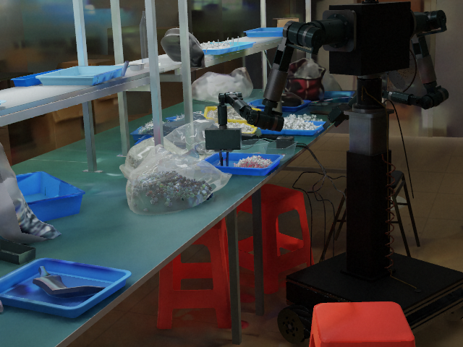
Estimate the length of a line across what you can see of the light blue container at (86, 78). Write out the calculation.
Physical size ≈ 32.4 cm
Edge pixels: (39, 80), (126, 71)
Size in the image = √((126 - 39)² + (80 - 71)²) = 87 px
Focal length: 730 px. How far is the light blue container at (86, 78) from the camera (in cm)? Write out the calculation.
Depth = focal length × physical size / size in the image = 730 × 32.4 / 87 = 271.9 cm
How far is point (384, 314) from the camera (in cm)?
230.7
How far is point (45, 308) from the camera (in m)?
1.768
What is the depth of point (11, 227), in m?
2.215
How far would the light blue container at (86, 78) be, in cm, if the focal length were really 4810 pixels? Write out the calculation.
Depth = focal length × physical size / size in the image = 4810 × 32.4 / 87 = 1791.3 cm
